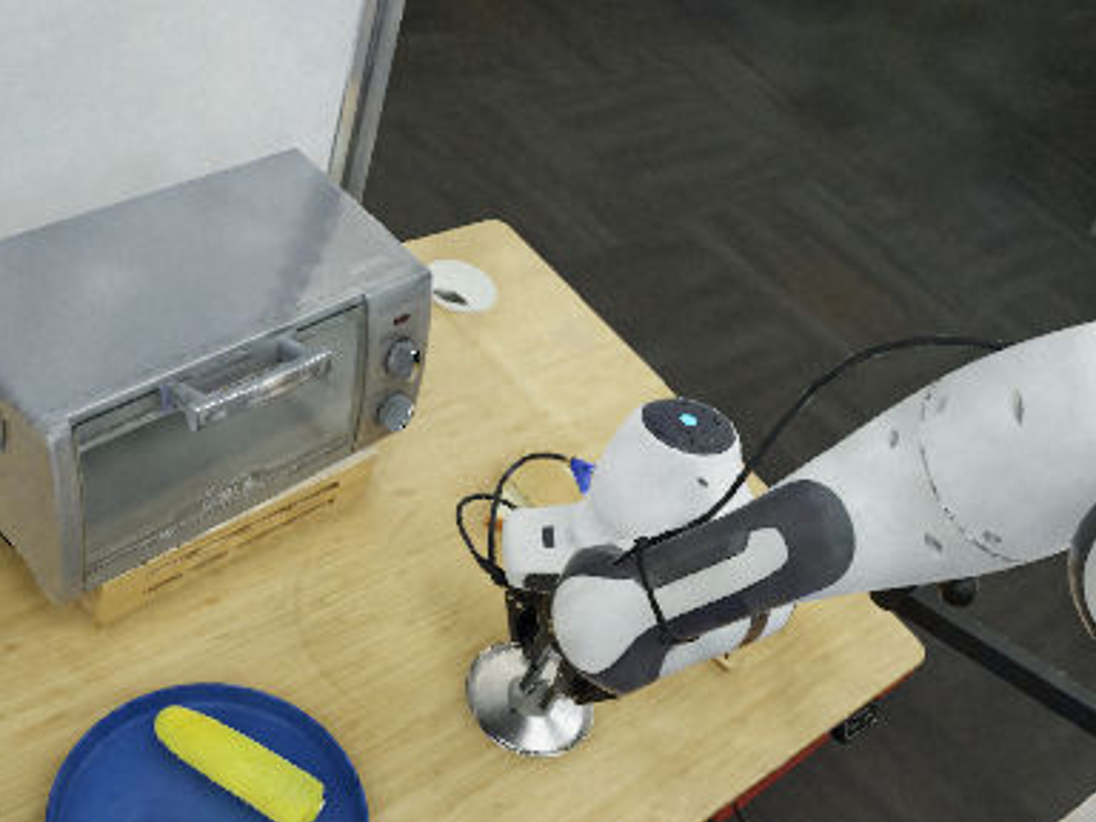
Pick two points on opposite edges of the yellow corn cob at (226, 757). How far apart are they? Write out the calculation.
True size: about 14.9 cm
Endpoints: (157, 715), (317, 813)
Apparent size = sqrt((317 - 157)^2 + (813 - 715)^2) = 188 px
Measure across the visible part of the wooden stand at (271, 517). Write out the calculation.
True size: about 30.2 cm
Endpoints: (83, 612), (373, 467)
Apparent size = sqrt((373 - 83)^2 + (612 - 467)^2) = 324 px
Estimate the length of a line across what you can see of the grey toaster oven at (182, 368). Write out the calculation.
True size: about 27.8 cm
Endpoints: (99, 208), (253, 506)
Apparent size = sqrt((253 - 99)^2 + (506 - 208)^2) = 335 px
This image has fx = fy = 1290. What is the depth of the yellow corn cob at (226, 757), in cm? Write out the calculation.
Distance = focal length * true size / apparent size = 1290 * 14.9 / 188 = 102.2 cm
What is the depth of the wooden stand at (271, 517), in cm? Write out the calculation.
Distance = focal length * true size / apparent size = 1290 * 30.2 / 324 = 120.2 cm
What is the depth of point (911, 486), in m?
0.682
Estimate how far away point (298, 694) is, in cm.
110.9
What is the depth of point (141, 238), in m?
1.060
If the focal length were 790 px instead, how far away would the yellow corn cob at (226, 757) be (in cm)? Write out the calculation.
Distance = focal length * true size / apparent size = 790 * 14.9 / 188 = 62.6 cm
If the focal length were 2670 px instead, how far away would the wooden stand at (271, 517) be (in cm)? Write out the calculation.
Distance = focal length * true size / apparent size = 2670 * 30.2 / 324 = 248.9 cm
